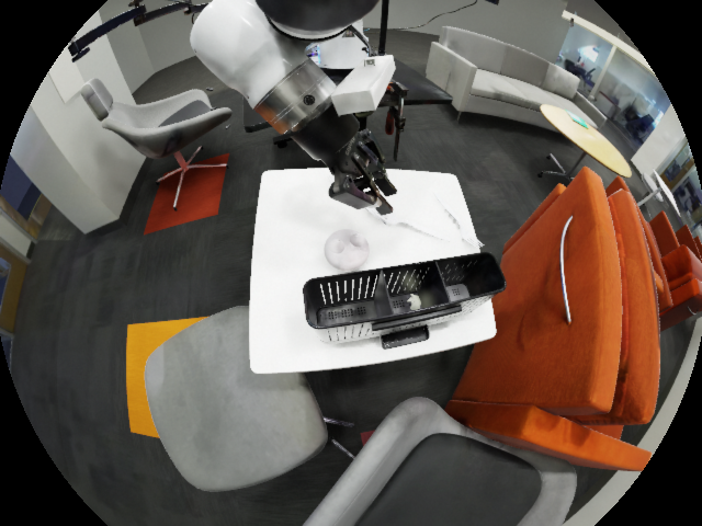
From the viewpoint of this photo, the grey lounge chair located at (174, 121) is 118.0 cm away.
Between the footstool located at (249, 443) and the black cutlery box located at (476, 277), the one lying at greater depth is the footstool.
The Euclidean distance from the black cutlery box located at (476, 277) to the grey lounge chair located at (174, 121) measures 189.8 cm.
